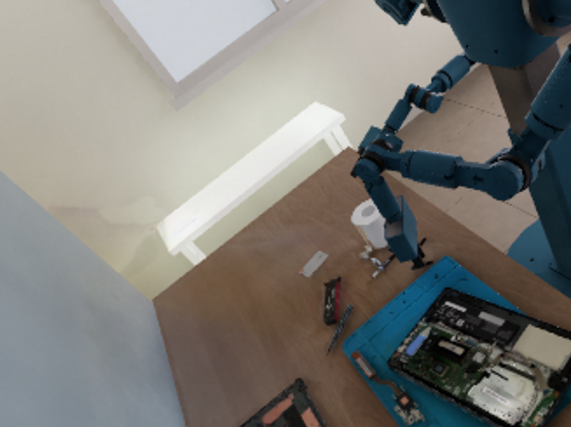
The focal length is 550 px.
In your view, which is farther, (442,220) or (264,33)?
(264,33)

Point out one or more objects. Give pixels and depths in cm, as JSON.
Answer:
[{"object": "laptop heatsink", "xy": [411, 408], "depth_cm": 105.9}]

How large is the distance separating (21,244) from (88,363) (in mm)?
352

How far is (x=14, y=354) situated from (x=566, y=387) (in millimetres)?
972

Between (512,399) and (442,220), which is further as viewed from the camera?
(442,220)

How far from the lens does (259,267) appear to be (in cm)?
174.2

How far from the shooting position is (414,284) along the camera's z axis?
1.307 meters

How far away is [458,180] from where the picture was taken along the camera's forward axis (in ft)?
3.467

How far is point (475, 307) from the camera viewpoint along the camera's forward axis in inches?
45.01

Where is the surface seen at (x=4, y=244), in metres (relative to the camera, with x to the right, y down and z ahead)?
(-0.603, 0.073, 1.319)

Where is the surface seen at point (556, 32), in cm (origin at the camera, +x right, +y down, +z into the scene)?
(53.1, -35.8, 102.4)

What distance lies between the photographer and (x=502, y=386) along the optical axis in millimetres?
970

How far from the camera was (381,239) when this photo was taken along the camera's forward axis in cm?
146.0

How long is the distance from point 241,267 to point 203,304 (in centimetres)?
16.3

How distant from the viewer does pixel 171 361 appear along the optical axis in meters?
1.638

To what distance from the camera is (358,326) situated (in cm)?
131.6

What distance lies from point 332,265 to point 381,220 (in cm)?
21.0

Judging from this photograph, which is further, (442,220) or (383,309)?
(442,220)
